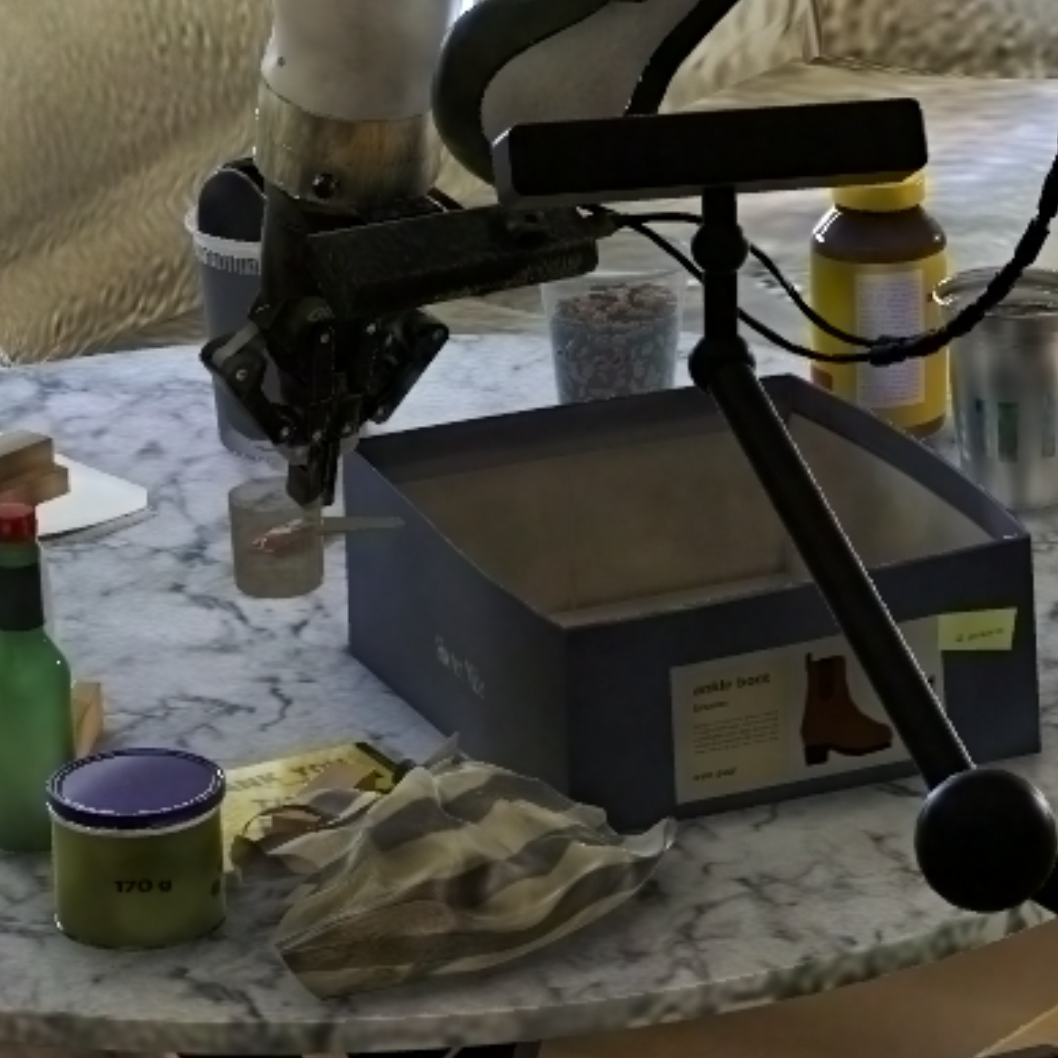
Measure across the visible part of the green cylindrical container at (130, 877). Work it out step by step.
True size: about 8.1 cm
Opposite edges: (54, 881), (222, 873)
Size in the image = sqrt((222 - 54)^2 + (881 - 873)^2) = 168 px
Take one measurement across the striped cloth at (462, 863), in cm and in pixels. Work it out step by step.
True size: about 10.2 cm
Opposite edges: (423, 764), (502, 962)
Size in the image = sqrt((502 - 423)^2 + (962 - 764)^2) = 213 px
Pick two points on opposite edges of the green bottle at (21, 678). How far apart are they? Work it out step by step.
True size: about 16.1 cm
Opposite edges: (11, 544), (35, 853)
Size in the image = sqrt((35 - 11)^2 + (853 - 544)^2) = 310 px
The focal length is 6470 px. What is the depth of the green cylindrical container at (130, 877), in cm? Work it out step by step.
Depth = focal length * true size / size in the image = 6470 * 8.1 / 168 = 311.9 cm
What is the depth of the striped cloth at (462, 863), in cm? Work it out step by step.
Depth = focal length * true size / size in the image = 6470 * 10.2 / 213 = 309.8 cm
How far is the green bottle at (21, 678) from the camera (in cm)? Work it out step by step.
Depth = focal length * true size / size in the image = 6470 * 16.1 / 310 = 336.0 cm
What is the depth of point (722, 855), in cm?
324.1
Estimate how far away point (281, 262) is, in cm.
306.3
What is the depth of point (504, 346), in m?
4.017
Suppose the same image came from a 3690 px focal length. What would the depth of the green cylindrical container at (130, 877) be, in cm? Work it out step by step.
Depth = focal length * true size / size in the image = 3690 * 8.1 / 168 = 177.9 cm
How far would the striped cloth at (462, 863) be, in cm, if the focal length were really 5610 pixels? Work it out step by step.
Depth = focal length * true size / size in the image = 5610 * 10.2 / 213 = 268.6 cm
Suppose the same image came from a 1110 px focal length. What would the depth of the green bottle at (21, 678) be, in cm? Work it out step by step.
Depth = focal length * true size / size in the image = 1110 * 16.1 / 310 = 57.6 cm
